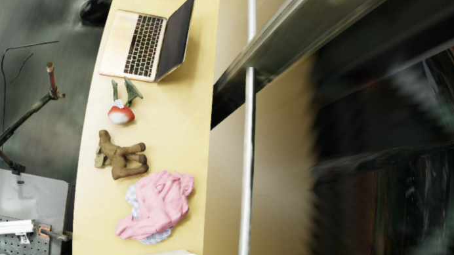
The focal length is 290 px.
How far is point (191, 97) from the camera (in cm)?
105.7
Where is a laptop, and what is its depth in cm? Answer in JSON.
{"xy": [128, 51], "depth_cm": 98.8}
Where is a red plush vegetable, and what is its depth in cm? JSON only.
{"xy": [116, 111], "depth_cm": 89.0}
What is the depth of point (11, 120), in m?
1.46
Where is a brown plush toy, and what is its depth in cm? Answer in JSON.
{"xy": [115, 152], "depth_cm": 87.8}
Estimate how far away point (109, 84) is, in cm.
96.4
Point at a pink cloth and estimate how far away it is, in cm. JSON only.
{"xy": [164, 198], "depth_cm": 89.1}
